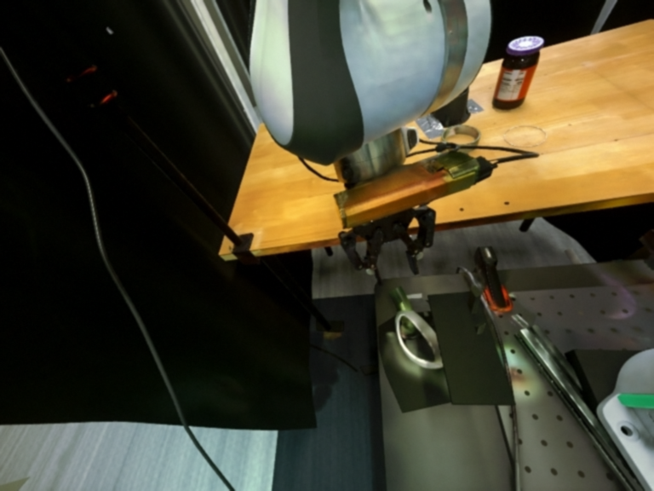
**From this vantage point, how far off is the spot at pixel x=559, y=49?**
Approximately 71.9 cm.

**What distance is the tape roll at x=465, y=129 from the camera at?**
Approximately 61.0 cm.

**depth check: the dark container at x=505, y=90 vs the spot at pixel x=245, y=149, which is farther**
The spot at pixel x=245, y=149.

